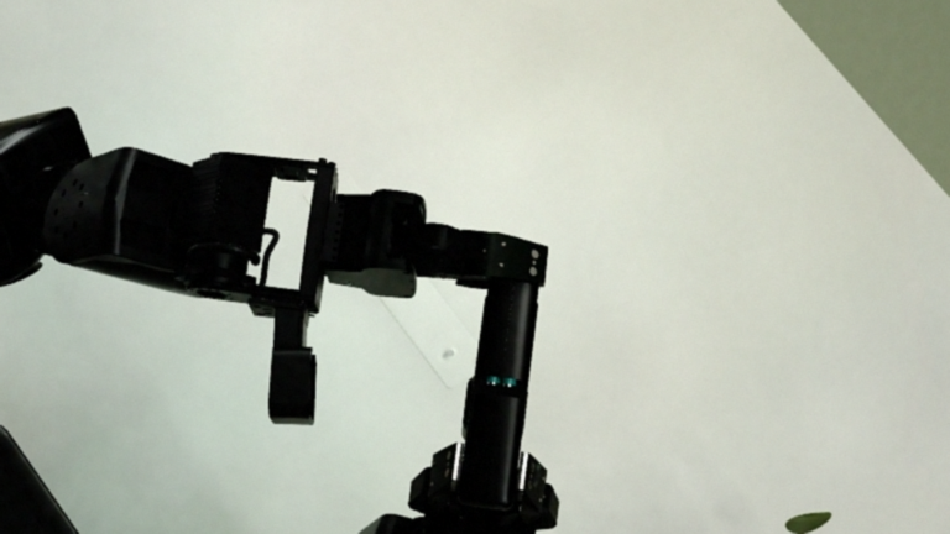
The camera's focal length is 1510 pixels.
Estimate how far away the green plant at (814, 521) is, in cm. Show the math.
Physical size ≈ 4.5 cm
Edge pixels: (786, 528), (831, 517)
Size in pixels = √((831 - 786)² + (528 - 517)²) = 46 px
Distance = focal length · physical size / size in pixels = 1510 · 4.5 / 46 = 147.7 cm
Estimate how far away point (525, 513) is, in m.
1.015
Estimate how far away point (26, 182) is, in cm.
122.6
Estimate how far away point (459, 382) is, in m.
1.694
